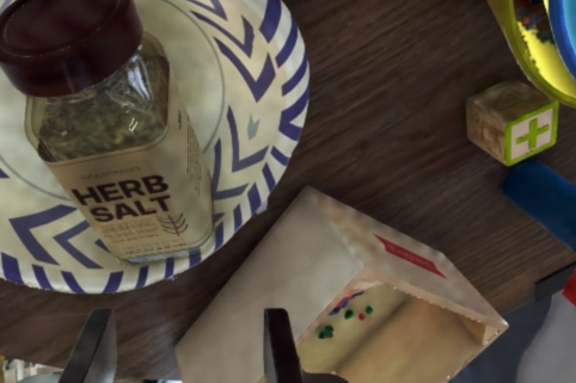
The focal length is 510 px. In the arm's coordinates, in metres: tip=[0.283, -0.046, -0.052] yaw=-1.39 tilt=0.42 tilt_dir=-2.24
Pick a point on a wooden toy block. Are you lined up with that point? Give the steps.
Wooden toy block: pixel (515, 136)
Spot straight below the gripper: (164, 242)
Offset right in the picture ~ 0.181 m
Offset up in the picture ~ 0.002 m
Picture right, in the arm's axes = (cos(yaw), sin(yaw)) = (cos(-1.39), sin(-1.39)) = (0.180, -0.984)
Picture up, in the arm's axes = (-sin(yaw), cos(yaw)) = (0.984, 0.180)
Move = offset right * picture right + offset up * picture up = 0.181 * (0.180, -0.984) + 0.002 * (0.984, 0.180) = (0.035, -0.178) m
New position = tip + move = (0.283, -0.046) + (0.035, -0.178) = (0.318, -0.224) m
Length of the move = sqrt(0.035**2 + (-0.178)**2) = 0.181 m
Lined up (within 0.02 m)? 0.181 >= 0.02, so no
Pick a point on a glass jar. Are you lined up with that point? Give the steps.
Glass jar: pixel (106, 164)
Spot straight below the gripper: (164, 242)
Offset right in the picture ~ -0.017 m
Offset up in the picture ~ 0.044 m
Picture right, in the arm's axes = (cos(yaw), sin(yaw)) = (cos(-1.39), sin(-1.39)) = (0.180, -0.984)
Picture up, in the arm's axes = (-sin(yaw), cos(yaw)) = (0.984, 0.180)
Move = offset right * picture right + offset up * picture up = -0.017 * (0.180, -0.984) + 0.044 * (0.984, 0.180) = (0.040, 0.025) m
New position = tip + move = (0.283, -0.046) + (0.040, 0.025) = (0.323, -0.021) m
Length of the move = sqrt(0.040**2 + 0.025**2) = 0.047 m
Lined up (within 0.02 m)? 0.047 >= 0.02, so no
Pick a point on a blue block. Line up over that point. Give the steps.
Blue block: pixel (562, 201)
Spot straight below the gripper: (164, 242)
Offset right in the picture ~ 0.225 m
Offset up in the picture ~ -0.043 m (as if seen from straight overhead; perspective puts the point's pixel above the landing spot)
Picture right, in the arm's axes = (cos(yaw), sin(yaw)) = (cos(-1.39), sin(-1.39)) = (0.180, -0.984)
Picture up, in the arm's axes = (-sin(yaw), cos(yaw)) = (0.984, 0.180)
Move = offset right * picture right + offset up * picture up = 0.225 * (0.180, -0.984) + (-0.043) * (0.984, 0.180) = (-0.002, -0.229) m
New position = tip + move = (0.283, -0.046) + (-0.002, -0.229) = (0.281, -0.275) m
Length of the move = sqrt((-0.002)**2 + (-0.229)**2) = 0.229 m
Lined up before the move (within 0.02 m)? 0.229 >= 0.02, so no
